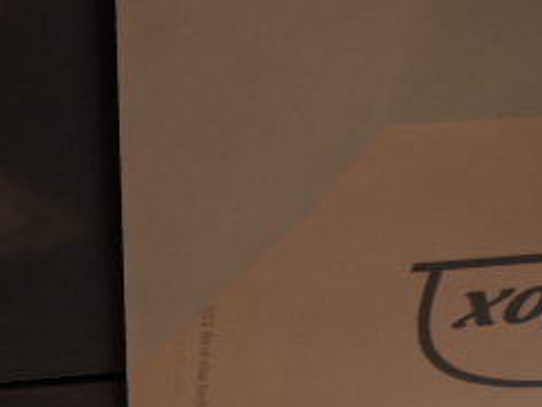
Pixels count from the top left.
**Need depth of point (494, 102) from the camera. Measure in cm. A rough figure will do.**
13 centimetres

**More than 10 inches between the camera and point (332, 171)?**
No

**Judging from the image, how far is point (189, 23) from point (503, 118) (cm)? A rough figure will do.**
7 centimetres

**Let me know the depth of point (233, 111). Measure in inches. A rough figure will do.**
4 inches

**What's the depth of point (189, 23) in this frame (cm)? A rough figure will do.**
10 centimetres

